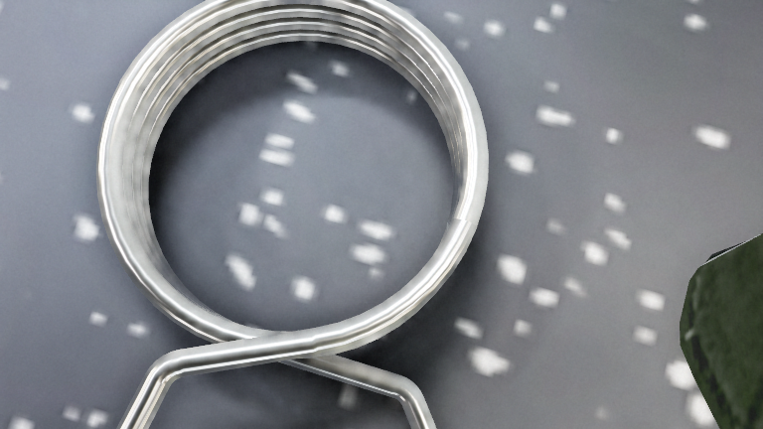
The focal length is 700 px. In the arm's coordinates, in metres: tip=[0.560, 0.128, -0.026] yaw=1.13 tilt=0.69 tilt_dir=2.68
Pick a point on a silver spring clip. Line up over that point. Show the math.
Silver spring clip: at (131, 107)
Spot straight below the gripper: (331, 275)
Offset right in the picture ≈ -0.030 m
Offset up in the picture ≈ 0.024 m
Picture right, in the arm's axes = (cos(yaw), sin(yaw)) = (cos(1.13), sin(1.13)) = (0.427, 0.904)
Picture up, in the arm's axes = (-sin(yaw), cos(yaw)) = (-0.904, 0.427)
Move = offset right × picture right + offset up × picture up = -0.030 × (0.427, 0.904) + 0.024 × (-0.904, 0.427) = (-0.035, -0.017) m
New position = tip + move = (0.560, 0.128) + (-0.035, -0.017) = (0.525, 0.111) m
Distance to move = √((-0.035)² + (-0.017)²) = 0.039 m
Lined up before moving (within 0.02 m)? 0.039 ≥ 0.02, so no
